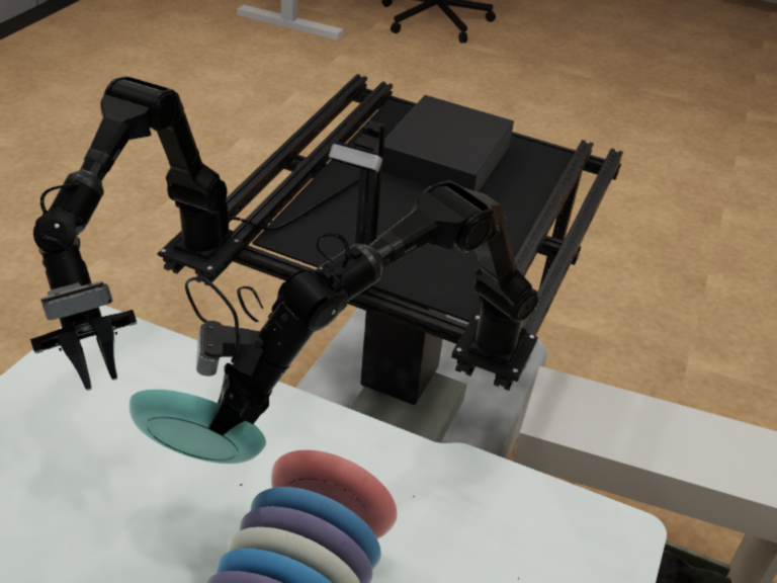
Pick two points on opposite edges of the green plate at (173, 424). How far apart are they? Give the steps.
True size ≈ 19.2 cm
Edges: (129, 405), (263, 449)
Size in the image = √((263 − 129)² + (449 − 405)²) = 141 px
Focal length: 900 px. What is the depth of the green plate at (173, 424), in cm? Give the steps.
Depth = focal length × true size ÷ size in the image = 900 × 19.2 ÷ 141 = 122.6 cm
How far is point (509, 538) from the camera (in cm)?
142.2
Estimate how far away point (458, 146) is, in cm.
201.4
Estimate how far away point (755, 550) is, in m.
2.036
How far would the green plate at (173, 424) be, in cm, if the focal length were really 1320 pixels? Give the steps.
Depth = focal length × true size ÷ size in the image = 1320 × 19.2 ÷ 141 = 179.7 cm
